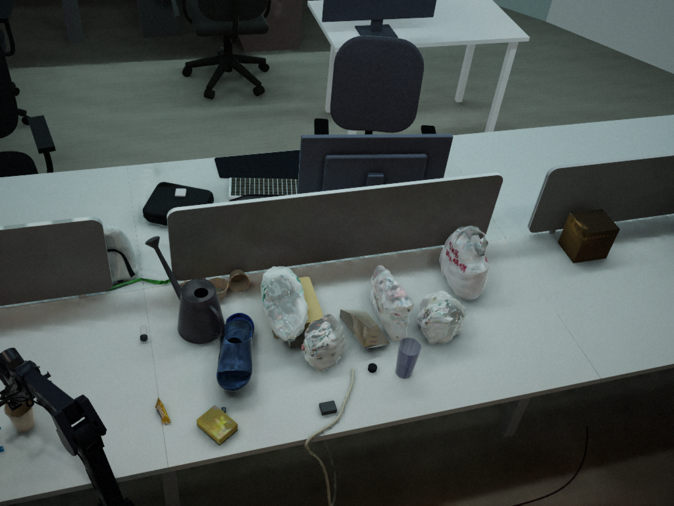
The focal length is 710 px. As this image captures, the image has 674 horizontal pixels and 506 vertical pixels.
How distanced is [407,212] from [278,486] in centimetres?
117.6

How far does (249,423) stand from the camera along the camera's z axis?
83.02 inches

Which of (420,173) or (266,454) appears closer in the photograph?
(420,173)

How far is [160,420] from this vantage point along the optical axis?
2.09 meters

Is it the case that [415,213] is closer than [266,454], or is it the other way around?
[415,213]

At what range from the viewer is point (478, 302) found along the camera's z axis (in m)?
2.57

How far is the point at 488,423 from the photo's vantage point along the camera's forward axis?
3083mm

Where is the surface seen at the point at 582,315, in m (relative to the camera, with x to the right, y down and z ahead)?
(0.882, 0.223, 2.565)

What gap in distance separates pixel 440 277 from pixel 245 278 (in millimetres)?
718

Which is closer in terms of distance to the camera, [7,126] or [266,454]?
[266,454]

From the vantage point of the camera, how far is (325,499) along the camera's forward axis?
275.6cm

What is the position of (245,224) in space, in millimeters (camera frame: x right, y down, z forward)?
(-306, -95, 2384)

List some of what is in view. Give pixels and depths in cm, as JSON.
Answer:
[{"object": "translucent plastic bag", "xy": [320, 338], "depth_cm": 221.8}, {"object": "dark watering can", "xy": [201, 305], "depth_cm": 222.0}, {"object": "white plastic bag", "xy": [386, 300], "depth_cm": 235.7}, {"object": "carrier bag", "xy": [470, 257], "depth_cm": 250.3}]

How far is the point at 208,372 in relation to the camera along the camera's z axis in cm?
223.2

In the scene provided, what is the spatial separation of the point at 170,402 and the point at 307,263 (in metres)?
0.75

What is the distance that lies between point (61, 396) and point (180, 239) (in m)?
0.82

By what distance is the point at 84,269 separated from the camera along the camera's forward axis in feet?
7.61

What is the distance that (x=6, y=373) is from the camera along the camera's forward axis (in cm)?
177.6
